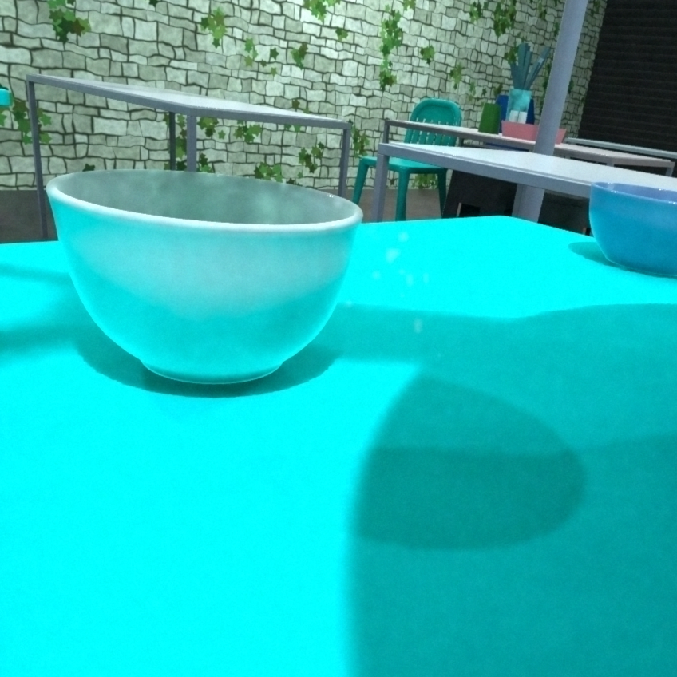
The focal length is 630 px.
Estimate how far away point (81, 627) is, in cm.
9.7
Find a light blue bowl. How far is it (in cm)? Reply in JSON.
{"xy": [631, 227], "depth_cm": 38.5}
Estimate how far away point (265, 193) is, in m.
0.214
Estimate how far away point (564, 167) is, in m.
1.464
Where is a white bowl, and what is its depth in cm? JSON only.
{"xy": [150, 285], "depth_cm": 14.8}
